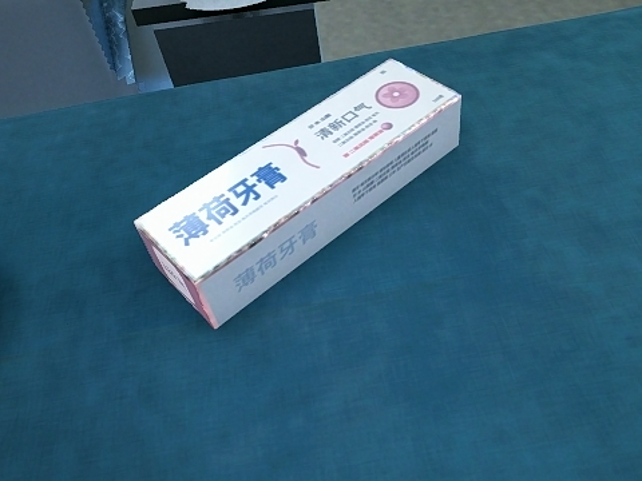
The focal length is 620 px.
(1) What's the distance to the white toothpaste box at (238, 246) from the camera position?
Solution: about 12.3 inches
(2) What's the distance to the surface at (186, 56) from the camera position?
Solution: about 22.2 inches
(3) What's the distance to the surface at (183, 257) from the camera position?
Solution: about 12.3 inches
(4) What's the distance to the surface at (109, 15) from the camera position?
Solution: about 27.3 inches
(5) What's the distance to the surface at (129, 60) from the camera position?
Solution: about 27.5 inches
